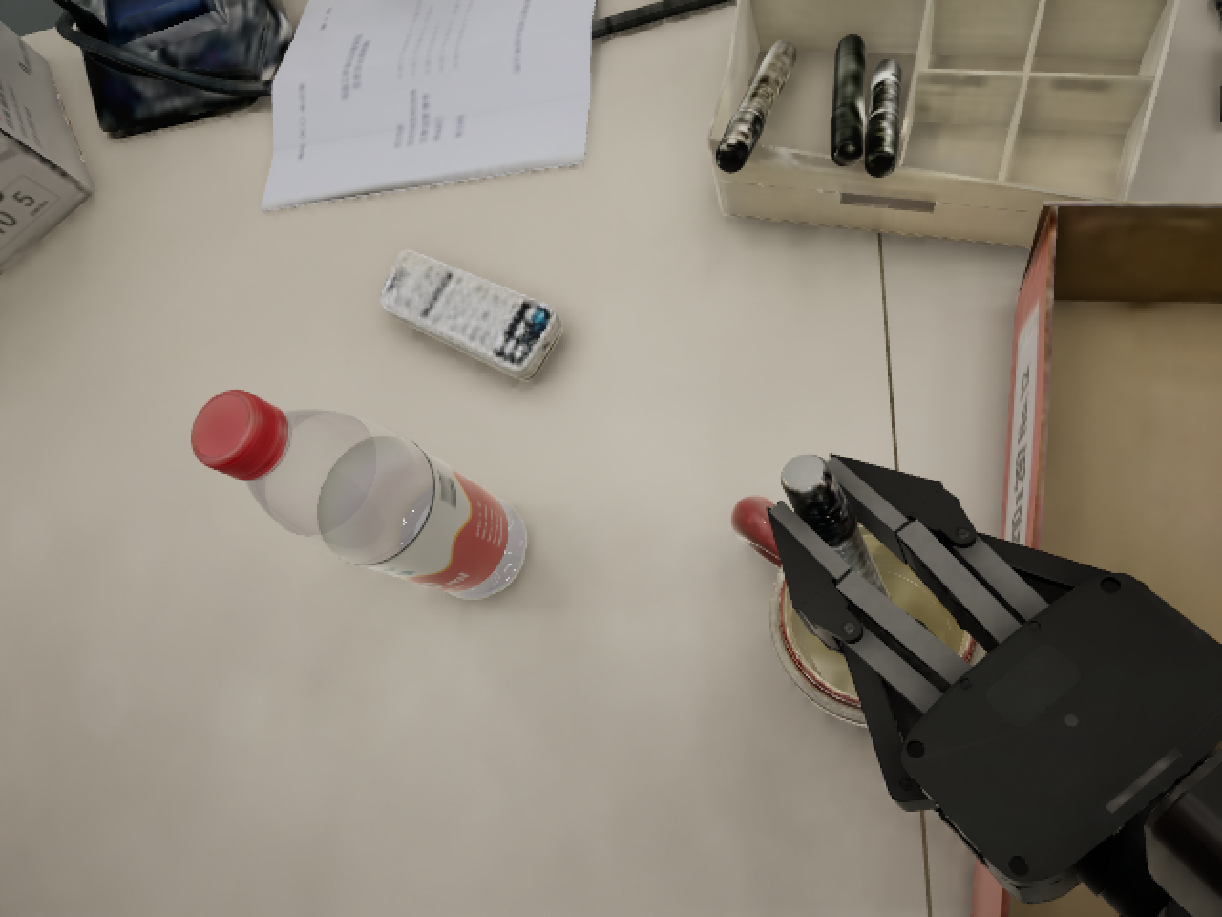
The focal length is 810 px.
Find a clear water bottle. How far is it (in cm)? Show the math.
Pixel: (388, 478)
Edge pixels: (363, 567), (420, 447)
Size in pixels = √((420 − 363)² + (567 − 447)²) = 133 px
Physical size ≈ 6.3 cm
Depth = focal length × physical size ÷ size in pixels = 810 × 6.3 ÷ 133 = 38.4 cm
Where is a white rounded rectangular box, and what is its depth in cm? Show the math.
Pixel: (510, 319)
Edge pixels: (453, 347), (486, 279)
Size in pixels = √((486 − 453)² + (347 − 279)²) = 76 px
Physical size ≈ 5.1 cm
Depth = focal length × physical size ÷ size in pixels = 810 × 5.1 ÷ 76 = 54.4 cm
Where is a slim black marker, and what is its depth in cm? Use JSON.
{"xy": [852, 65], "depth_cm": 46.3}
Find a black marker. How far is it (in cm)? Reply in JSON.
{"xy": [886, 86], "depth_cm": 45.2}
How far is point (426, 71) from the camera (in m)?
0.642
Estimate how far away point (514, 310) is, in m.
0.529
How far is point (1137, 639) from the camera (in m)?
0.207
